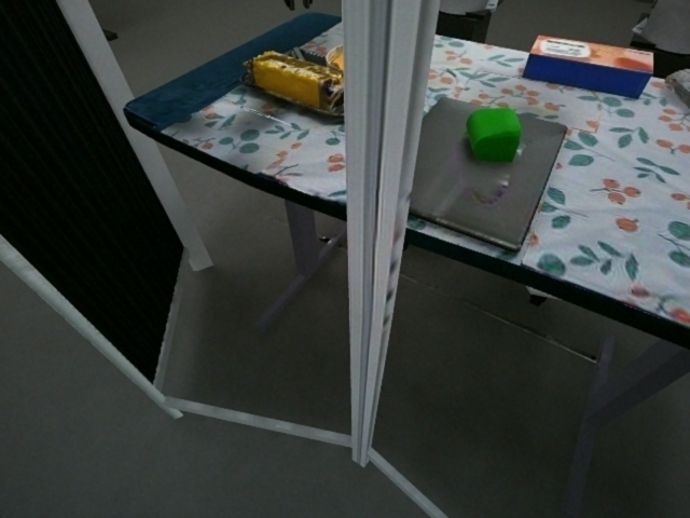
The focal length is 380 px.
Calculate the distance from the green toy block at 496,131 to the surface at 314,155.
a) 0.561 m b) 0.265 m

b)

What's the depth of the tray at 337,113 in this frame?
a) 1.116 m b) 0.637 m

b)

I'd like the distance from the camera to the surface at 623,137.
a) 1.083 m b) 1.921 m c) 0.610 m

c)

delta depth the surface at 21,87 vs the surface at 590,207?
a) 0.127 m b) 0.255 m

a)

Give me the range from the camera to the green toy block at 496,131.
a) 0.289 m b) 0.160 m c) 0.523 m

c)

